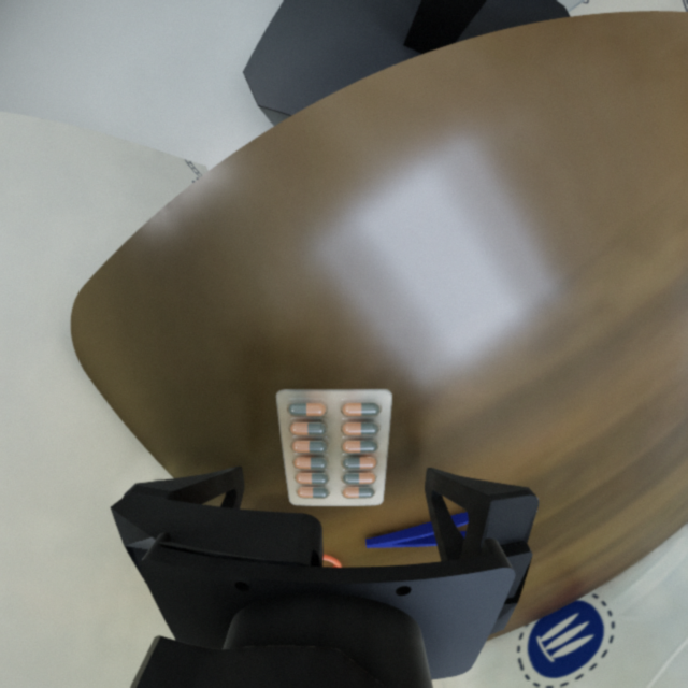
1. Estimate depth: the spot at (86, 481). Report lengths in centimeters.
Approximately 13.3 cm.
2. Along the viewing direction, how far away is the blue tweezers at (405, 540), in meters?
Approximately 0.200 m.
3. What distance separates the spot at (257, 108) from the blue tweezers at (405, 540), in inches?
It's about 36.8 in.
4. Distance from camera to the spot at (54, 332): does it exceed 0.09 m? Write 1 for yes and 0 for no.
1
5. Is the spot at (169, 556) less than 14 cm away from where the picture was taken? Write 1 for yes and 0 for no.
1
